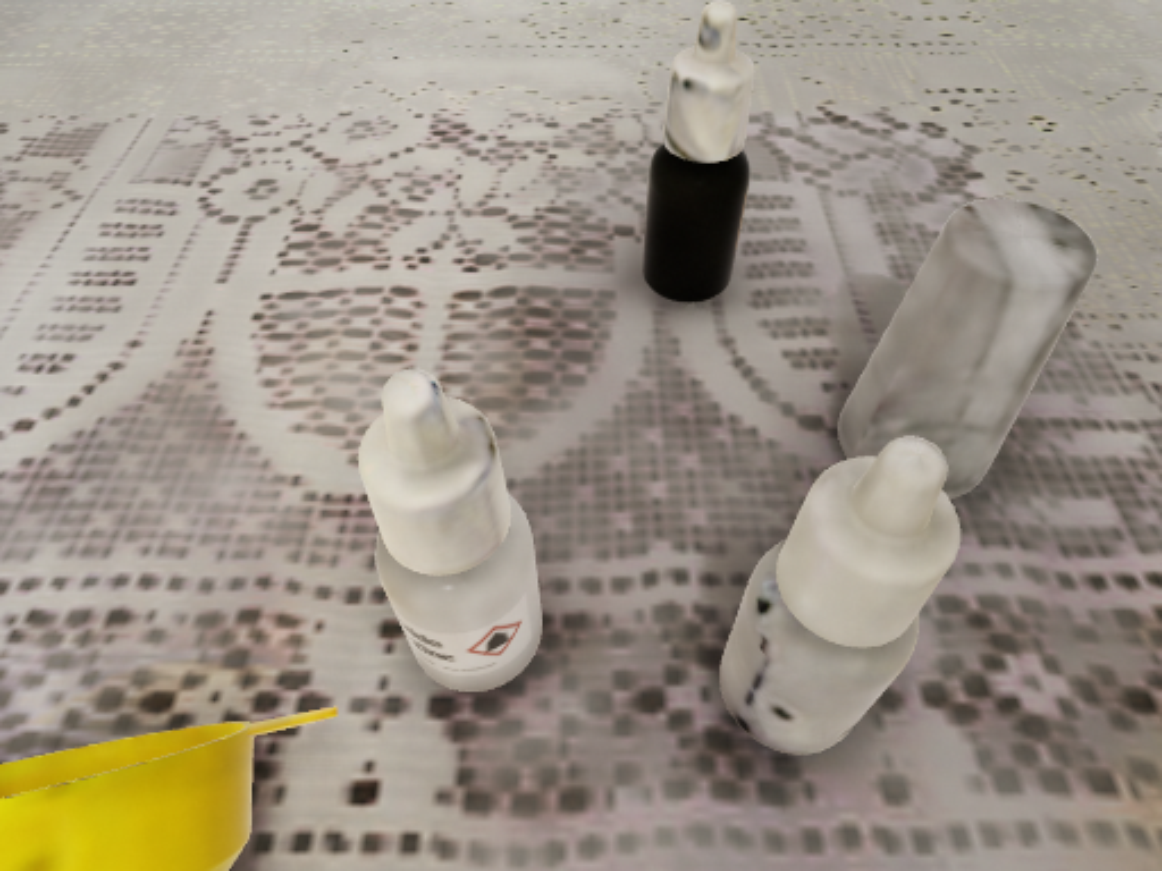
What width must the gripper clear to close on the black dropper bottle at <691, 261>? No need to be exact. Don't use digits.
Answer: One inch
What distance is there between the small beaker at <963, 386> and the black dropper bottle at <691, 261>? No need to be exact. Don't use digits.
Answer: Three inches
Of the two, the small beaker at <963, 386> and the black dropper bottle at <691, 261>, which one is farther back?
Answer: The black dropper bottle
